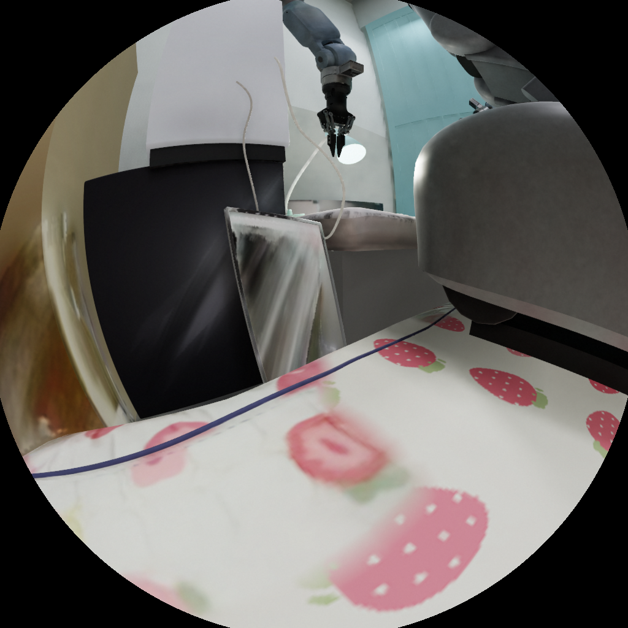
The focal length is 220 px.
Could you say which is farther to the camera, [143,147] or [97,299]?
[143,147]

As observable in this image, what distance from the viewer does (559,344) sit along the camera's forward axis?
14.3 cm

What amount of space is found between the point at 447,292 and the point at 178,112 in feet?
1.34

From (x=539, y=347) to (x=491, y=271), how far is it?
14.1cm

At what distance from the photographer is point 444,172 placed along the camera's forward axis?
0.16 m

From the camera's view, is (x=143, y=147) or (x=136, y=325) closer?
(x=136, y=325)

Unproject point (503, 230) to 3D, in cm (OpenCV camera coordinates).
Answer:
(15.0, -6.6, 12.4)

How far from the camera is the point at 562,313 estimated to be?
91 millimetres

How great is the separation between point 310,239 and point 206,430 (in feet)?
0.85

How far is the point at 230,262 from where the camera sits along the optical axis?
0.26 metres

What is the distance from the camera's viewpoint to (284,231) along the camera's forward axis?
270 mm

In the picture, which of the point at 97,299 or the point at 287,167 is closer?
the point at 97,299

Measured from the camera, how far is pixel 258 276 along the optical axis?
24.4 centimetres

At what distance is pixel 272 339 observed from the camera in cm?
25.3

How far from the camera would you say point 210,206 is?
22.5cm

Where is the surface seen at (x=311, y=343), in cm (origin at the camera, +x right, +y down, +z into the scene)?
(-0.3, 3.8, 29.3)

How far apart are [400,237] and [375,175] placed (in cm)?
90.1
